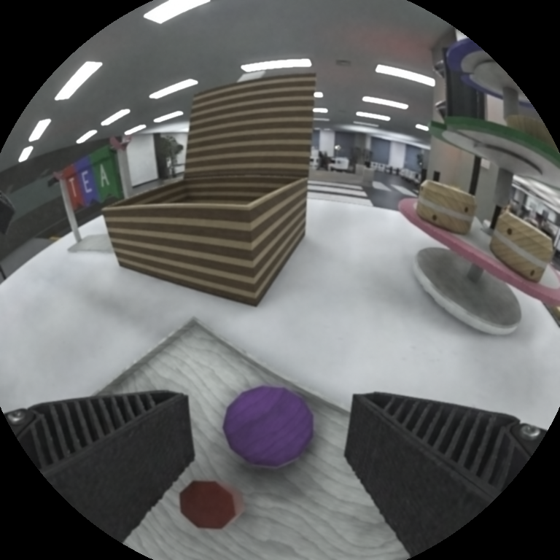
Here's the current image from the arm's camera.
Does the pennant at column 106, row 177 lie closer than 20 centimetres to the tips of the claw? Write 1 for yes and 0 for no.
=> 0
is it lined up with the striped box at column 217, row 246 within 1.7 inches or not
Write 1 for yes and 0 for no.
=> 0
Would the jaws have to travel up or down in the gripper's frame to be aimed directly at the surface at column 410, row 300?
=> For pointing at the surface at column 410, row 300, the required vertical shift in the gripper frame is up.
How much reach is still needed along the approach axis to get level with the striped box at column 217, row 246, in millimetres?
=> Estimated 70 millimetres.
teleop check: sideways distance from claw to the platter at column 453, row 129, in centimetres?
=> From here, 15.6 centimetres to the right.
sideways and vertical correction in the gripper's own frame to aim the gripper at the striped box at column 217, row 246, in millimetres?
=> Move 39 millimetres to the left and 82 millimetres up.
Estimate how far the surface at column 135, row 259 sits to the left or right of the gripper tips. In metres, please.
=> Maybe 0.150 metres to the left.
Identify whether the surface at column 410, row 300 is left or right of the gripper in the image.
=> Confirmed: right.
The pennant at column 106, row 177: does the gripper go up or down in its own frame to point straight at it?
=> In the gripper frame, pointing straight at the pennant at column 106, row 177 requires the gripper to move up.
